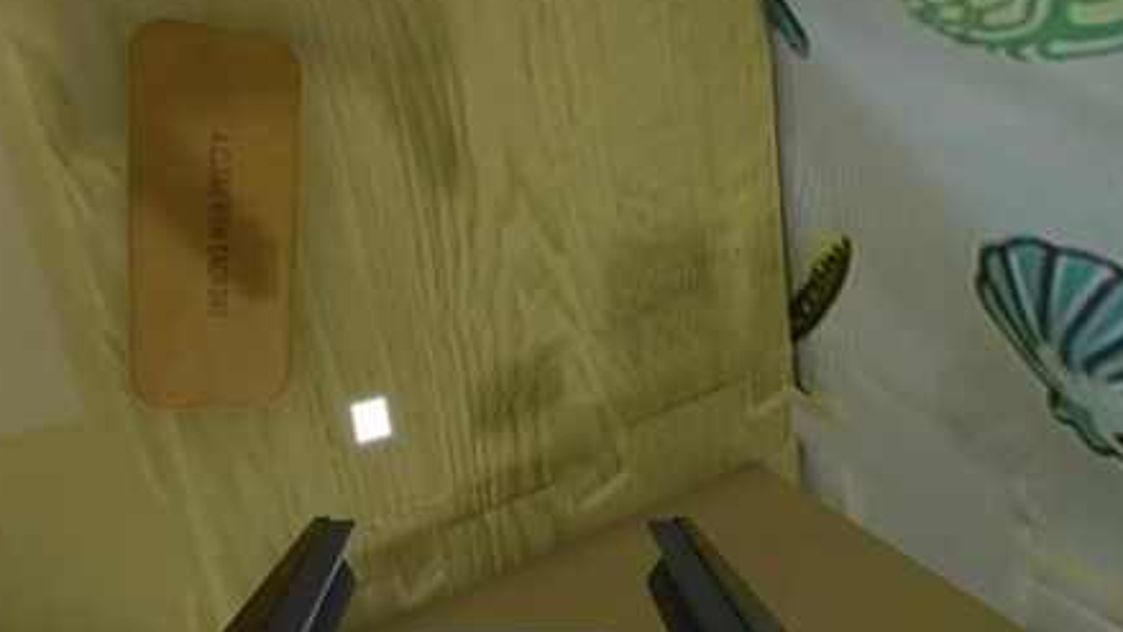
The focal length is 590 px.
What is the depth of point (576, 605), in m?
0.33
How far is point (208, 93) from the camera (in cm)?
23.5
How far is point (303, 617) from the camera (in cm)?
12.2
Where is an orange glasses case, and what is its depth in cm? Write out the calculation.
Pixel: (195, 165)
Edges: (213, 23), (213, 409)
Size in pixels = 409 − 23 = 386 px
Actual size ≈ 16.1 cm
Distance from the camera = focal length × actual size ÷ size in pixels = 590 × 16.1 ÷ 386 = 24.6 cm
